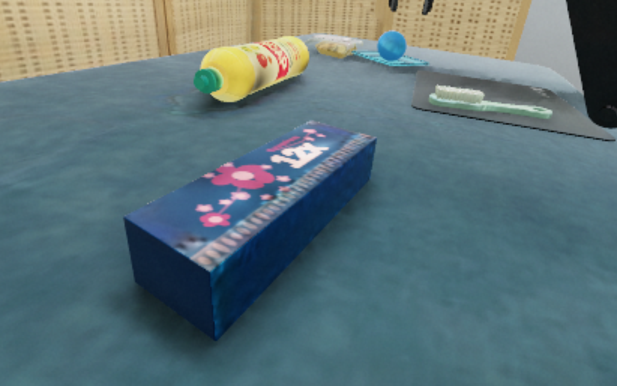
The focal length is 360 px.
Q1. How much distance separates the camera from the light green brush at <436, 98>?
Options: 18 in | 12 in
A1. 18 in

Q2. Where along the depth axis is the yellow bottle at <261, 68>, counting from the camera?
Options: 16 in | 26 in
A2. 16 in

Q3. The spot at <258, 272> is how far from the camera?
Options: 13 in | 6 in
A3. 6 in

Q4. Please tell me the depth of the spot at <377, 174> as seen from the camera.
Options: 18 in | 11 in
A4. 11 in

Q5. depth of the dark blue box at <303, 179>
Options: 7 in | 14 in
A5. 7 in

